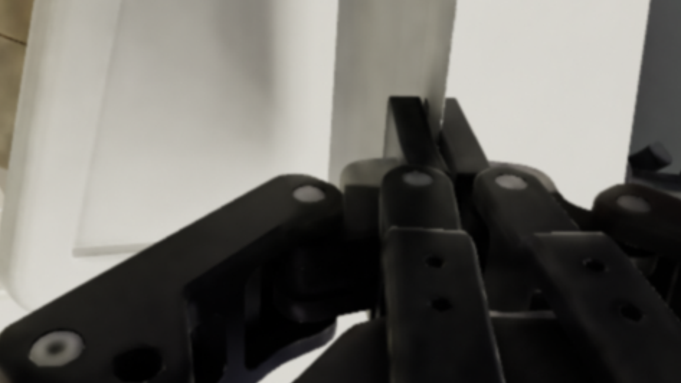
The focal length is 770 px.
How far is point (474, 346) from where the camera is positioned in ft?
0.276

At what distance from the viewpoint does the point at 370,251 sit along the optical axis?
4.82 inches

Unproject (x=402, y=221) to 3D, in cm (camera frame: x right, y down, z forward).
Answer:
(0.9, 0.4, 11.4)

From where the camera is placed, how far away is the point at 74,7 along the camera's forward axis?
23.1cm

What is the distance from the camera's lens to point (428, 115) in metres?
0.163

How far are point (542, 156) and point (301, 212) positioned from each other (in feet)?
2.161

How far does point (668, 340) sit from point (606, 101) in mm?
745

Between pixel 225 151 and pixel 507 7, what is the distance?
1.238 feet

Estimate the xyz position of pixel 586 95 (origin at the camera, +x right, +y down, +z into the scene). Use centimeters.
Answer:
(23.8, -9.4, 75.5)

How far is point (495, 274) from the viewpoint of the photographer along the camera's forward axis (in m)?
0.119

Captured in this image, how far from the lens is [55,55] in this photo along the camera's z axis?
0.764ft

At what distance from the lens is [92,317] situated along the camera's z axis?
9.1cm

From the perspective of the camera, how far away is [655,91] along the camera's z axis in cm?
195.1

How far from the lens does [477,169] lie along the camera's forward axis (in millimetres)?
137

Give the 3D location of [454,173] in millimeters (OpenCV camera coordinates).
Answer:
(20, -3, 138)
